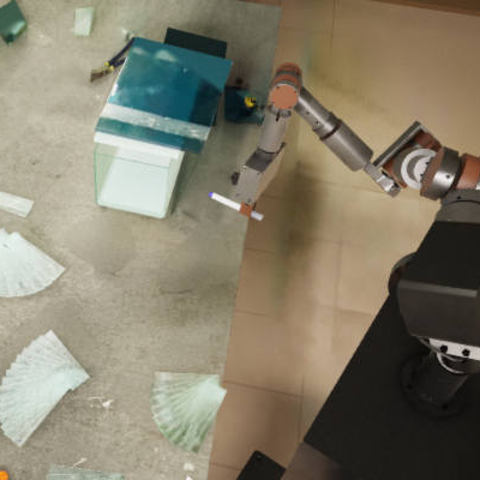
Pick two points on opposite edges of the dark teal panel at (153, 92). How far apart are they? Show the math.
True span ≈ 25.7 cm
Opposite edges: (115, 83), (216, 109)
Span in the image = √((216 − 115)² + (109 − 83)²) = 104 px
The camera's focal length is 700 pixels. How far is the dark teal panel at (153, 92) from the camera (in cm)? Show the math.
Depth = focal length × true span ÷ span in the image = 700 × 25.7 ÷ 104 = 173.0 cm
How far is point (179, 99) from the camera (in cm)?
167.4
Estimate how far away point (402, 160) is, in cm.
126.8
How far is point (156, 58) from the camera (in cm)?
176.3
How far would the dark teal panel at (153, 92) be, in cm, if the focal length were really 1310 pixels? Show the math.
Depth = focal length × true span ÷ span in the image = 1310 × 25.7 ÷ 104 = 323.7 cm
